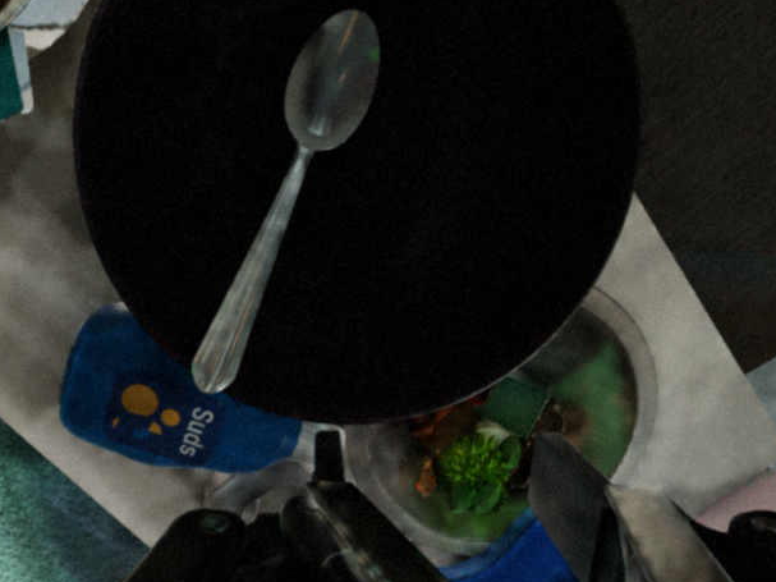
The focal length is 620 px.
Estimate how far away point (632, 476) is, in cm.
34.2
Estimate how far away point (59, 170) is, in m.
0.27
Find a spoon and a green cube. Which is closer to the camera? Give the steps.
Spoon: at (329, 106), depth ≈ 23.1 cm
Green cube: at (514, 401), depth ≈ 35.9 cm
Compare the depths: 23.1 < 35.9
Closer to the camera: spoon
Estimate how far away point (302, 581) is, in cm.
11.6
